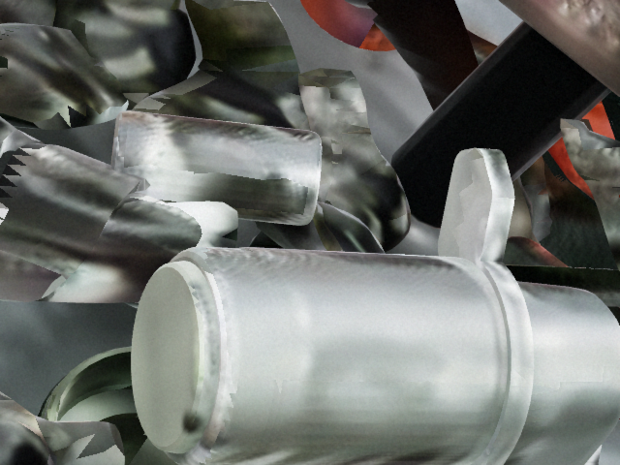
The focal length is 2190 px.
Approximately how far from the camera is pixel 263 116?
0.754m

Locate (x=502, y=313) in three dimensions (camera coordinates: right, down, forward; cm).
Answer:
(5.5, 2.3, 62.4)

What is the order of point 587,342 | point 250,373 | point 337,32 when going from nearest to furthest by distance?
point 250,373, point 587,342, point 337,32

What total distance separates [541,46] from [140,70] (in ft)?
0.476

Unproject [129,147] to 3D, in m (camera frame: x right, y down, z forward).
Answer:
(-0.057, -0.027, 0.686)

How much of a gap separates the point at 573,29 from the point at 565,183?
165mm

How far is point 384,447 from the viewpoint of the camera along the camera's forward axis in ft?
2.015

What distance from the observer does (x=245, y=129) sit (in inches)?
27.44

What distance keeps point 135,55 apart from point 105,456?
20.1cm

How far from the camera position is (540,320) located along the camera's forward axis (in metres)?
0.637

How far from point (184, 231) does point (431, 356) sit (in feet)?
0.333

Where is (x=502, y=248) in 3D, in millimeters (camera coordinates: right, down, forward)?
(56, 5, 639)

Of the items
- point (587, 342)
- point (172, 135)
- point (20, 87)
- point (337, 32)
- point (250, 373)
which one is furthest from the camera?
point (337, 32)

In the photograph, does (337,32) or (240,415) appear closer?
(240,415)

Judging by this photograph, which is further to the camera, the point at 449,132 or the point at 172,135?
the point at 449,132

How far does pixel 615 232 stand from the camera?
0.718 meters

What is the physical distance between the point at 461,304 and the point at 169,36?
0.682ft

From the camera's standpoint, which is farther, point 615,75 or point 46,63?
point 46,63

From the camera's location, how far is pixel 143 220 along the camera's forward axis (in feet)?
2.213

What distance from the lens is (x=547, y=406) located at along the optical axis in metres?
0.636

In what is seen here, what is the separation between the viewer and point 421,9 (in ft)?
2.768

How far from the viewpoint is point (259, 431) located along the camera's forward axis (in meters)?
0.594

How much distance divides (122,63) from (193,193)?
0.098 metres
